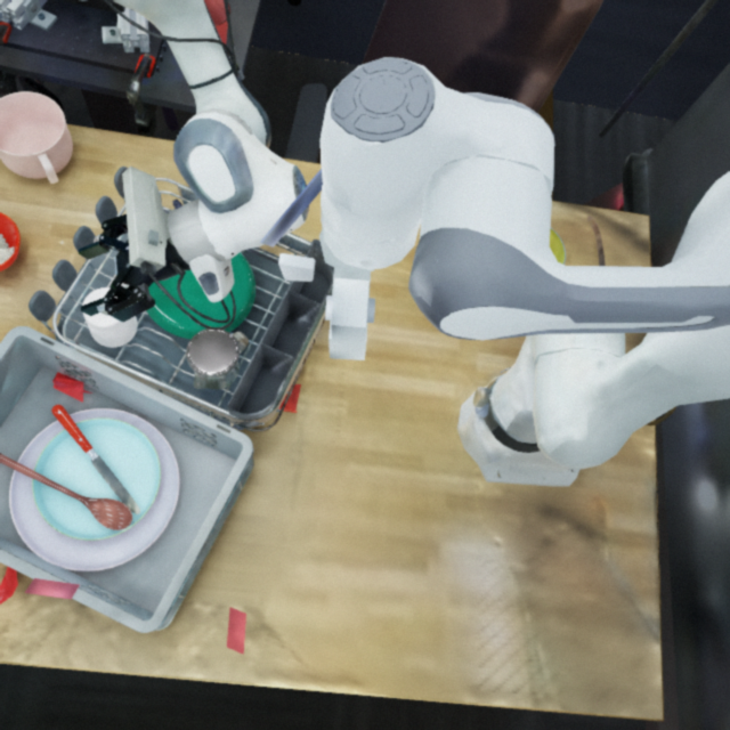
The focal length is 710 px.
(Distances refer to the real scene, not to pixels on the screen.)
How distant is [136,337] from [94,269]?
0.127m

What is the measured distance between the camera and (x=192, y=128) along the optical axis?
0.832 m

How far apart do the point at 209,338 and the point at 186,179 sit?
0.271 metres

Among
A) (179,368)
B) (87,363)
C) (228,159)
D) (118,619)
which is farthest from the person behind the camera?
(179,368)

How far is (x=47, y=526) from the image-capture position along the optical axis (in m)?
1.064

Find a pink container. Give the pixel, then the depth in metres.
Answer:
[41, 154], 1.176 metres

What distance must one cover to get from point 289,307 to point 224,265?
19.9 centimetres

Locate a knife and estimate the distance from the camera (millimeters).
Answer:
(126, 496), 1085 millimeters

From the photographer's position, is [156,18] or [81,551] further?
[81,551]

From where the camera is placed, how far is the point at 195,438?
1129mm

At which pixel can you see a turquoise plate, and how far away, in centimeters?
[140, 475], 110.4 centimeters

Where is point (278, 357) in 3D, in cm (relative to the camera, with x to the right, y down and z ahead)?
(-12.9, -1.1, 106.9)

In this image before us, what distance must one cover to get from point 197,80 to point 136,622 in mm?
706

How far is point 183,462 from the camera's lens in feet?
3.691

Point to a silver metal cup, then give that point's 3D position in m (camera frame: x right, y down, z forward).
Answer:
(219,364), at (-0.214, -0.001, 1.049)

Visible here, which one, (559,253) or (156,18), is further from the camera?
(559,253)

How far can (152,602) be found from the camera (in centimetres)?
105.2

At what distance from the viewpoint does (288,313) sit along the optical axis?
1155 millimetres

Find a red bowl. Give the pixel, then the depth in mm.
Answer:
[8, 230], 1187 mm

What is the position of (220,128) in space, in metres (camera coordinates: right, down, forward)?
(-0.168, -0.276, 0.829)

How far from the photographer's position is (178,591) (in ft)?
3.133

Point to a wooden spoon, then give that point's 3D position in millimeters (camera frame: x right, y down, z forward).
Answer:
(108, 512), at (-387, 223, 1076)

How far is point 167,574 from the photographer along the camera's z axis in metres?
1.068
